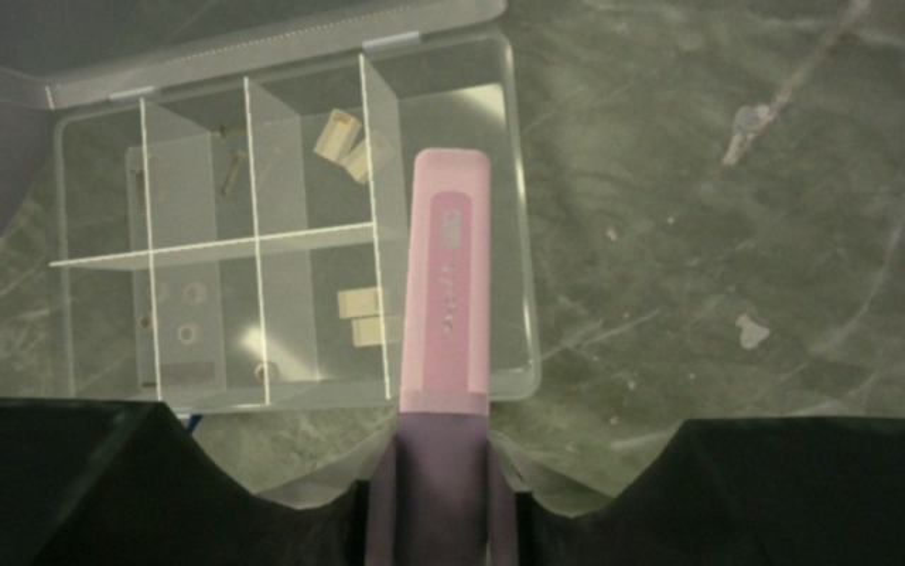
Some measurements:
How much is the width of the pink highlighter pen at 440,280? No need to be exact. Tell me briefly.
Around 0.02 m across.

What's the real length of the pink highlighter pen at 440,280, longest dimension? No need to be exact. Tell me briefly.
About 0.08 m, I think.

Tell me which of the network plug at 338,146 and the pink highlighter pen at 440,280 is more distant from the lens. Tell me briefly.
That's the network plug.

